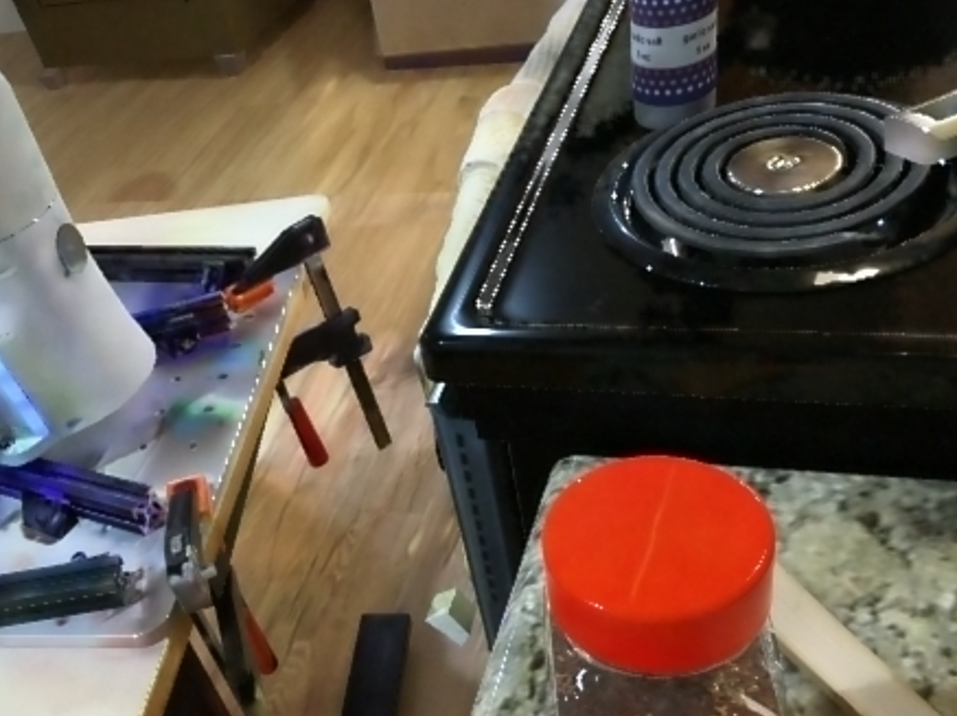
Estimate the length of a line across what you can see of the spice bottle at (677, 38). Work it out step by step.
Physical size ~ 4.4 cm
Edge pixels: (631, 38), (715, 38)
Apparent size = 715 - 631 = 84 px
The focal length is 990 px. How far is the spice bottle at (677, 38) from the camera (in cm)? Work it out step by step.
Depth = focal length * physical size / apparent size = 990 * 4.4 / 84 = 51.9 cm
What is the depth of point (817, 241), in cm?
44.6
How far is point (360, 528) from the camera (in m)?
1.686
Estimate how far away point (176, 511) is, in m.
0.642
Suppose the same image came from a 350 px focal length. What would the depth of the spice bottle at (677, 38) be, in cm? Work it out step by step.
Depth = focal length * physical size / apparent size = 350 * 4.4 / 84 = 18.3 cm
